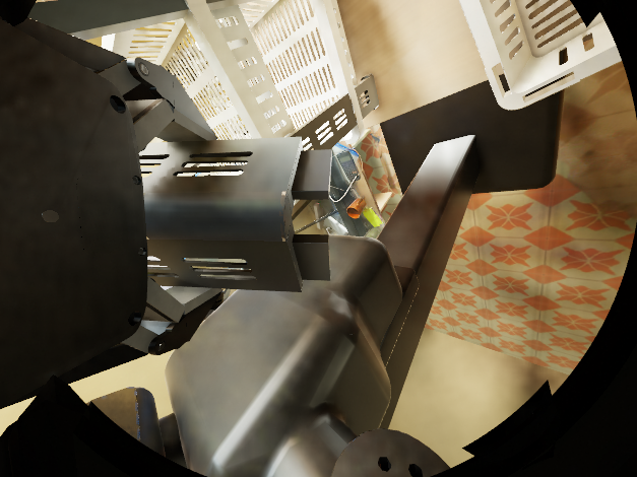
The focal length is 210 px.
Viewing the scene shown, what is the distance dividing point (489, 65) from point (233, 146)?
0.336 metres

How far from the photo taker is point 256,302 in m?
0.312

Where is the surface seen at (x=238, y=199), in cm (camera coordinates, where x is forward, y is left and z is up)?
(8.9, 3.4, 1.7)

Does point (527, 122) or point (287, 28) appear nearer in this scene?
point (287, 28)

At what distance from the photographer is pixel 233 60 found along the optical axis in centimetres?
21.4

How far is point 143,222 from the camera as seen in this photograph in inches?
2.87

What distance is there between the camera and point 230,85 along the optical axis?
219 mm

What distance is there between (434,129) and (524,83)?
689 mm

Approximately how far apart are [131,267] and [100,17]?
20.5 cm

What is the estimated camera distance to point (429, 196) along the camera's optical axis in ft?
2.144

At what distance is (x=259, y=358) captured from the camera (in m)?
0.229

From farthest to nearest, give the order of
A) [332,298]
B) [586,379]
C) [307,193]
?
[332,298]
[307,193]
[586,379]

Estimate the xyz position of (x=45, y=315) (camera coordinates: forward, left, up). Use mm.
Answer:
(49, 63, -18)

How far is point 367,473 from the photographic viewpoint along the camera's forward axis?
0.419 feet

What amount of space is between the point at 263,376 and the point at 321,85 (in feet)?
1.738

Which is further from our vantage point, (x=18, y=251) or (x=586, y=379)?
(x=18, y=251)

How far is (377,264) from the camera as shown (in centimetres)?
33.1
